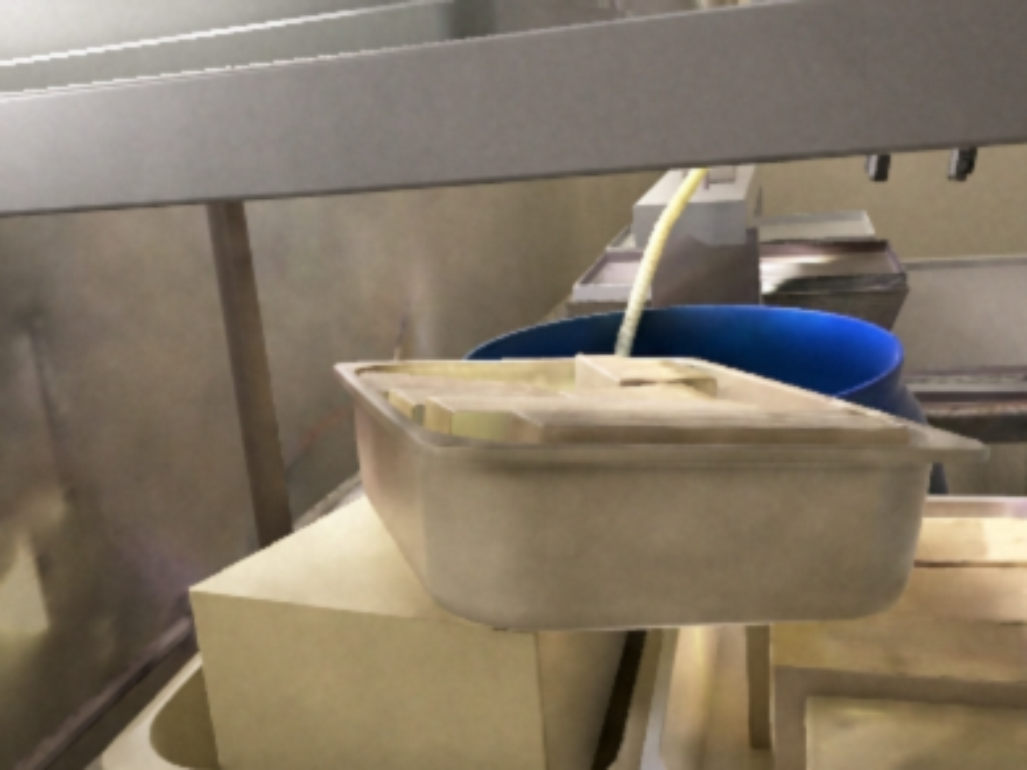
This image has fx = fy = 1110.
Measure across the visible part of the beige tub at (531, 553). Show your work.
Physical size ≈ 33.8 cm
Opposite edges: (365, 494), (926, 494)
Size in pixels = 926 − 365 = 561 px
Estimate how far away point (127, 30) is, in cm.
40.3
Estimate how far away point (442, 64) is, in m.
0.299
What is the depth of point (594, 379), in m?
0.869
